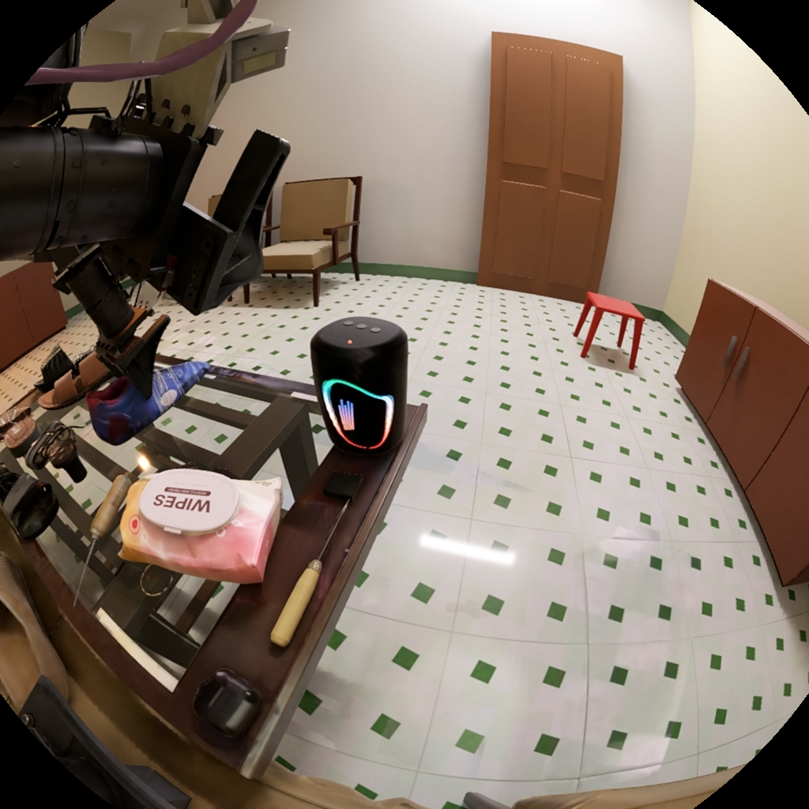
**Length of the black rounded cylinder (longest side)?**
About 15.0 centimeters

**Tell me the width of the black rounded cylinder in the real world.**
About 9.6 centimeters

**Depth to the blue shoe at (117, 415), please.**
About 35.3 centimeters

